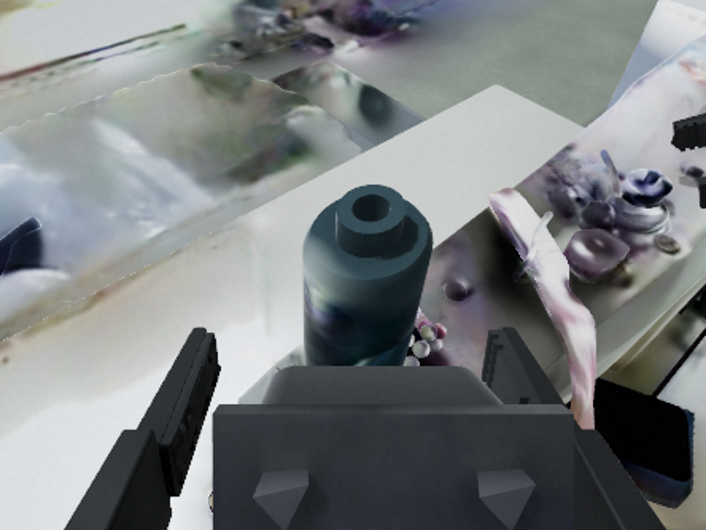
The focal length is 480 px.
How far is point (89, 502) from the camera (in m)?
0.076
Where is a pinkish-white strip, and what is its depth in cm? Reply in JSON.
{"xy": [584, 338], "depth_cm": 20.3}
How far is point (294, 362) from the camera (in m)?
0.198
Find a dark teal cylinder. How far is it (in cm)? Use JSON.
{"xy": [372, 314], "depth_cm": 13.0}
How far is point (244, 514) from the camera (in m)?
0.036
